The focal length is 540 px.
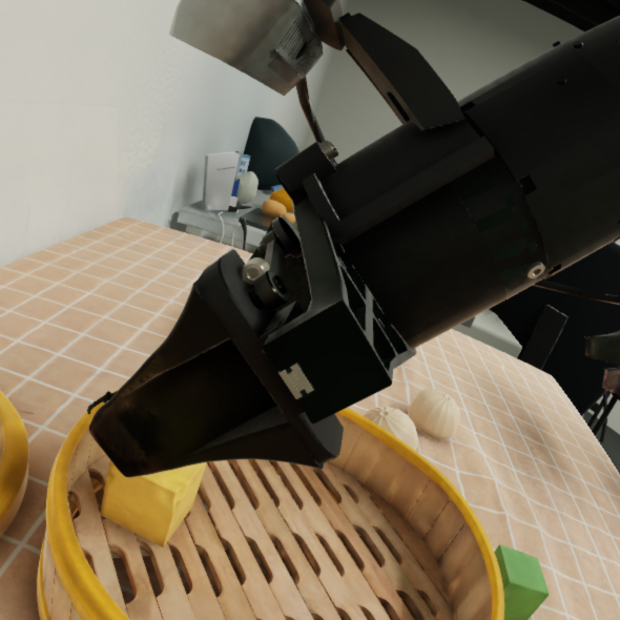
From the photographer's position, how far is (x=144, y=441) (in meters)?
0.15

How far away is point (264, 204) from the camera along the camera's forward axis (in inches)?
53.65

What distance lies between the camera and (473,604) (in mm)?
233

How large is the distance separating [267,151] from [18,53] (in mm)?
1441

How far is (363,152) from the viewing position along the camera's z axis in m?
0.15

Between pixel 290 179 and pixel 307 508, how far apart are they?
19.7cm

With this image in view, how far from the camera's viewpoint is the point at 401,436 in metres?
0.40

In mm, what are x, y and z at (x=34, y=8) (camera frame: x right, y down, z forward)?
(-247, -324, 444)

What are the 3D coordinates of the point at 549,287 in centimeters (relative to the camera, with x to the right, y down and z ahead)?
(14.2, -2.0, 30.3)

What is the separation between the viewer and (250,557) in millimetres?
234

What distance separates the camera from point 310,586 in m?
0.23

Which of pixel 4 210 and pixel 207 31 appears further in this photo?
pixel 4 210

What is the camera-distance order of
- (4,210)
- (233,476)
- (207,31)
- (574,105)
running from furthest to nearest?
(4,210) > (233,476) > (574,105) > (207,31)

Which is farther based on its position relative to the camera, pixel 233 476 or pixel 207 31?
pixel 233 476

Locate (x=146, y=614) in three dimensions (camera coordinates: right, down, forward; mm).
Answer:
(-62, 120, 181)

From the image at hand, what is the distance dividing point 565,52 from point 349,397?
11.8 centimetres

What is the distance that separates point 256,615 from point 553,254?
181 mm

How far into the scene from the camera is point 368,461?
0.33 meters

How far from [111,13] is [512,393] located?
2.390ft

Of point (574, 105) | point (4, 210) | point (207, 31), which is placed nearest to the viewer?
point (207, 31)

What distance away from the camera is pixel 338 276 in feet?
0.38

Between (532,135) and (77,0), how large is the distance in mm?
583

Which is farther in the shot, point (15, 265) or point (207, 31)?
point (15, 265)
